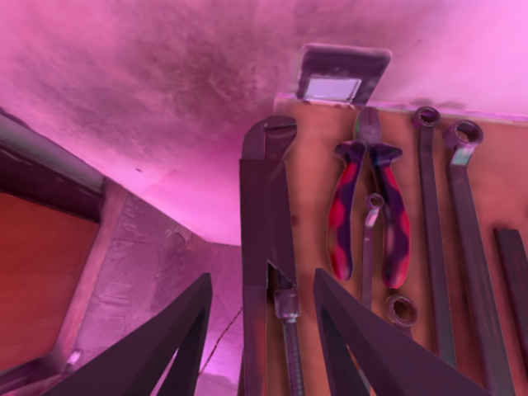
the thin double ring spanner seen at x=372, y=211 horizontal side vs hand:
Right.
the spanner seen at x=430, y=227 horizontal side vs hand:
Right.
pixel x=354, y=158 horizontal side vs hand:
Right.
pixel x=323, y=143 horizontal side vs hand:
Right.
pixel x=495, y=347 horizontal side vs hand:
Right.
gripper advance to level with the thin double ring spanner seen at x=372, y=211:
72mm.
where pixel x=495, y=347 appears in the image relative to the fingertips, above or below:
Below.
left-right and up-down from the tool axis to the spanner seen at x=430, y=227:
128mm right, 15mm down.
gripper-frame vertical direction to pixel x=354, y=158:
Up.
